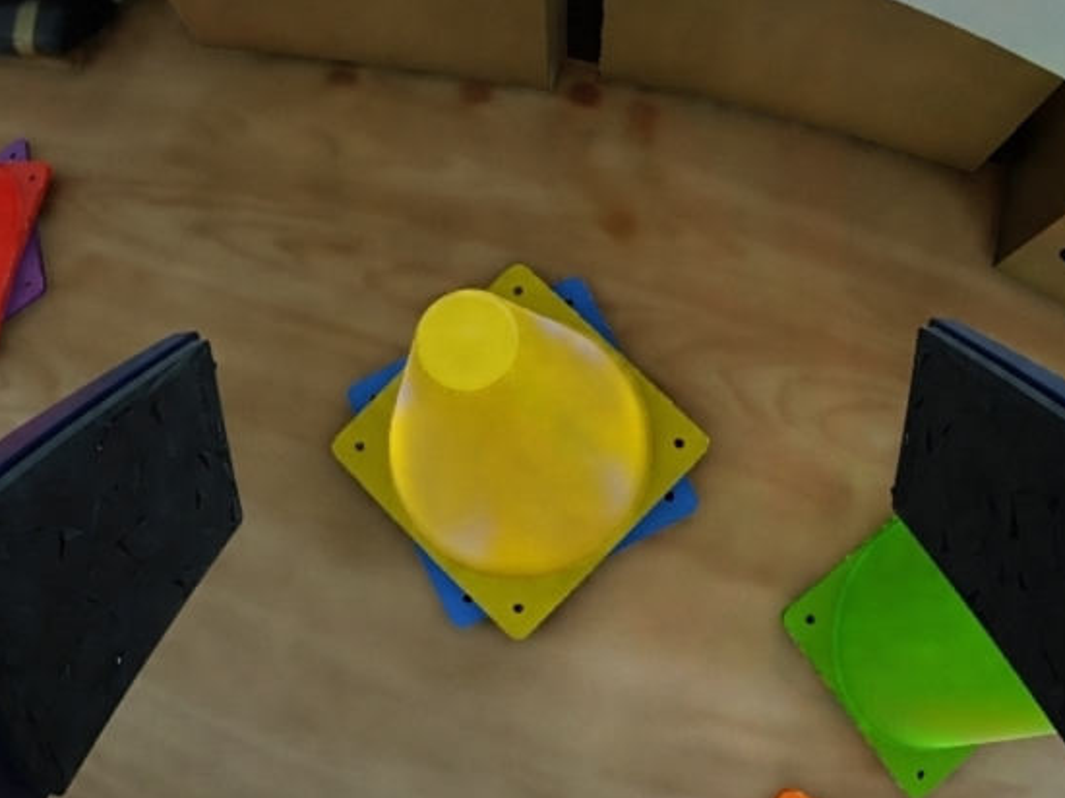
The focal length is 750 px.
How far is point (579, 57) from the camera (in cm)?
38.5
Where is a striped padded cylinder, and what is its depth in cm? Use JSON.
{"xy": [20, 10], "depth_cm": 36.5}
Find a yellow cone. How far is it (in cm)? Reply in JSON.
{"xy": [523, 432], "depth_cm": 20.3}
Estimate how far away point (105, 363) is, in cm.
35.9
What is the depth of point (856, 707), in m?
0.333
